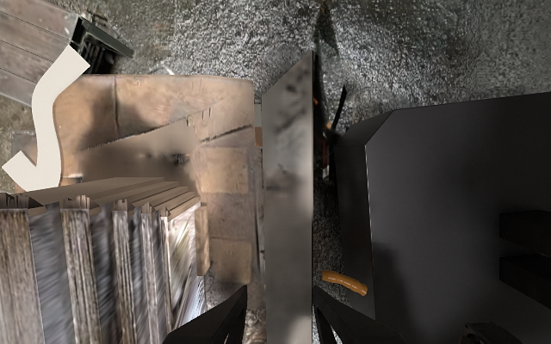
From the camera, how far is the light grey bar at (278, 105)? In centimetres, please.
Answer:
13.5
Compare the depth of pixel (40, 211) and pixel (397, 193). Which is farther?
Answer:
pixel (397, 193)
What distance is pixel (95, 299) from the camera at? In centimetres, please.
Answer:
8.2
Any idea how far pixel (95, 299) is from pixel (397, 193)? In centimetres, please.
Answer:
45.3
